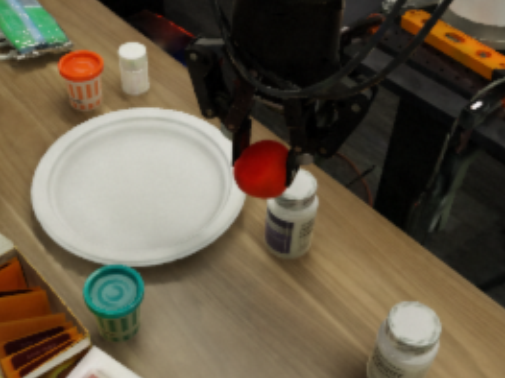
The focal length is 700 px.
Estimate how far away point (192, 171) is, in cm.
75.3
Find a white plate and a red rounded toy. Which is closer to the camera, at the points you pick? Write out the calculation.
White plate: pixel (169, 179), depth ≈ 74.5 cm
Red rounded toy: pixel (260, 167), depth ≈ 52.6 cm
Comparison: 52.6 < 74.5
Closer: red rounded toy
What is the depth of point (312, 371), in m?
0.592
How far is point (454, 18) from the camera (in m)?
1.076
